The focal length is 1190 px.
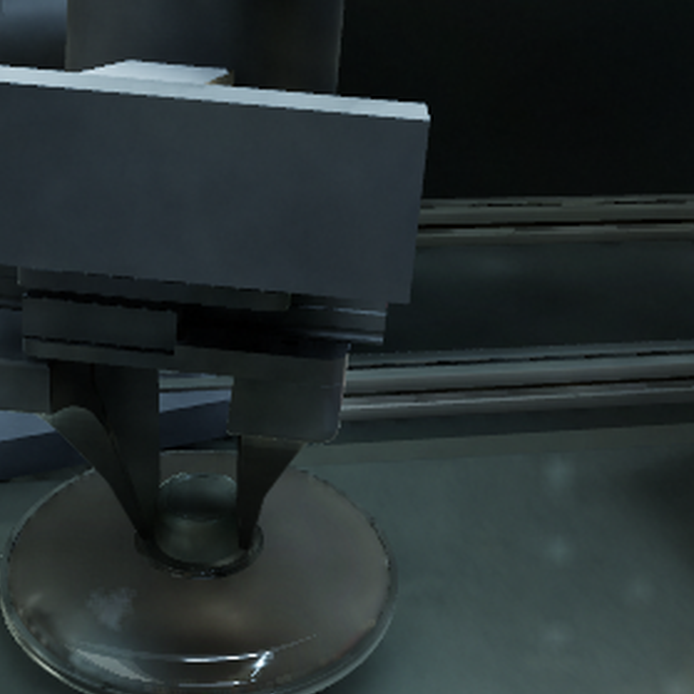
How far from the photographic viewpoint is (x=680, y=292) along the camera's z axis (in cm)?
60.7

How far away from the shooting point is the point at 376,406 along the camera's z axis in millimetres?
467

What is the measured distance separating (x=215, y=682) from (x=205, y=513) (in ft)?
0.16

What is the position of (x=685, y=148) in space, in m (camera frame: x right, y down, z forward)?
(0.186, -0.109, 0.669)

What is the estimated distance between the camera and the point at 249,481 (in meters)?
0.29

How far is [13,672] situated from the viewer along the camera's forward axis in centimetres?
32.9

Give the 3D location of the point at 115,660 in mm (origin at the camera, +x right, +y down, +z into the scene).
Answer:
(-59, 79, 297)

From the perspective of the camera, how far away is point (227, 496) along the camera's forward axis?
332 millimetres

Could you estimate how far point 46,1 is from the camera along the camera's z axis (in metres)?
0.37

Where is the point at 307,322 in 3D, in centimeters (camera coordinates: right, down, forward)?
(-0.8, -0.4, 22.3)

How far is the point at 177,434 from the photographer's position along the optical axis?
1.434 ft

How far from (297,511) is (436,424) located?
0.426 ft

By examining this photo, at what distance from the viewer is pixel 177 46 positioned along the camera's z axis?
0.23 m

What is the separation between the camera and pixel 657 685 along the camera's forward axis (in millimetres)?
348

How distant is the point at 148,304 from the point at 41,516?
5.80 inches
